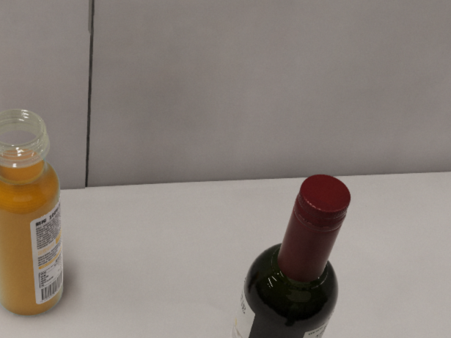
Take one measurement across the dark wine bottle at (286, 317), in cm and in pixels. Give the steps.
True span ≈ 5.9 cm
Edge pixels: (239, 300), (324, 331)
Apparent span = √((324 - 239)² + (331 - 300)²) = 90 px
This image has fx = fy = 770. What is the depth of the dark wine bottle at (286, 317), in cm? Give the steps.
Depth = focal length · true span / apparent span = 770 · 5.9 / 90 = 50.5 cm
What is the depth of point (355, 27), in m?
0.63
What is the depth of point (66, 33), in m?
0.58
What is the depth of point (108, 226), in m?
0.69
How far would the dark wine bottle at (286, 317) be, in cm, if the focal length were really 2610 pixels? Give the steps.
Depth = focal length · true span / apparent span = 2610 · 5.9 / 90 = 171.1 cm
